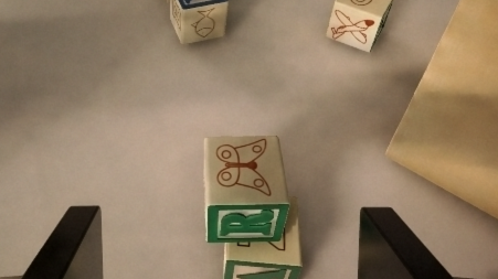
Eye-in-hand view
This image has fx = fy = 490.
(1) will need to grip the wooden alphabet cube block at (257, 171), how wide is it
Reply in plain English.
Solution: Just about 0.03 metres.
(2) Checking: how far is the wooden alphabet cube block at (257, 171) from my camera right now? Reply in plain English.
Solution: Maybe 0.18 metres.
